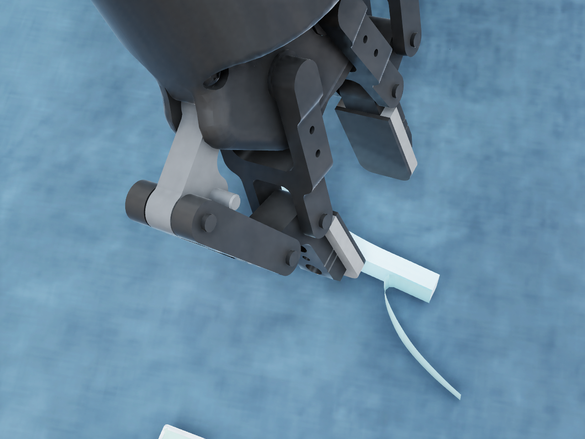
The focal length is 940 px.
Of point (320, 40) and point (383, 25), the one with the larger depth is point (383, 25).
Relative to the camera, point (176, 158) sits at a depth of 10.0 inches.
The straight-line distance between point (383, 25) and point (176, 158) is 4.2 inches.
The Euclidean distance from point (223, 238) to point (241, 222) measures 0.3 inches.
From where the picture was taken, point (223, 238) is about 10.2 inches away.
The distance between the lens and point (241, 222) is 10.4 inches.
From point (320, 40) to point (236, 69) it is 1.6 inches.
